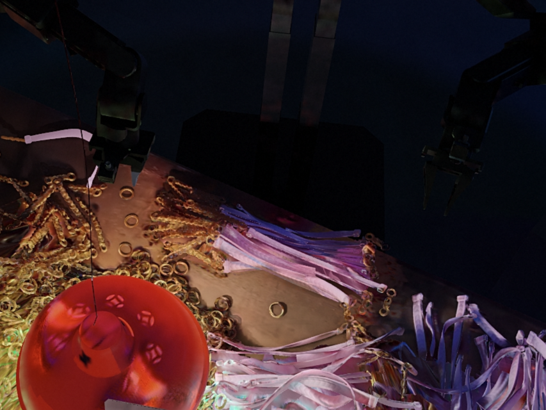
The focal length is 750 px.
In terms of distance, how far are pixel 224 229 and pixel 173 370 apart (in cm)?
43.5

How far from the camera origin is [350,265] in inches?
55.29

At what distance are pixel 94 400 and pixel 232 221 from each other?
20.42 inches

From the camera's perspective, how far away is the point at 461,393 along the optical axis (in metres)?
1.265

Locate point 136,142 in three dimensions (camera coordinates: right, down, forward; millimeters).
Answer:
(-233, -106, 1274)

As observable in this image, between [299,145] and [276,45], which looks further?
[299,145]

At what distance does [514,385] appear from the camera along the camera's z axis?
1.261 metres

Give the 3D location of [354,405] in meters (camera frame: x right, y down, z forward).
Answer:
(0.132, 0.323, 1.214)

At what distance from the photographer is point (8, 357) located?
1234 millimetres

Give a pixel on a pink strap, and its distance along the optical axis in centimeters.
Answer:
(333,383), 123.8 centimeters

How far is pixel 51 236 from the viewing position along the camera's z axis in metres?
1.416

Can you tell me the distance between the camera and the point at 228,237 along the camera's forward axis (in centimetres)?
142.9

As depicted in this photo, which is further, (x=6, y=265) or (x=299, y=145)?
(x=299, y=145)

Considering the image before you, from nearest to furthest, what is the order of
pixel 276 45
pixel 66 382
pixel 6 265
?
pixel 66 382, pixel 6 265, pixel 276 45

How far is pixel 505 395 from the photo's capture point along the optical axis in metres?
1.263

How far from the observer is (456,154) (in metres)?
1.198

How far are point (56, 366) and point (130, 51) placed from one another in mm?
502

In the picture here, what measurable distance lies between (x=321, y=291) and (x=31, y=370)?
22.91 inches
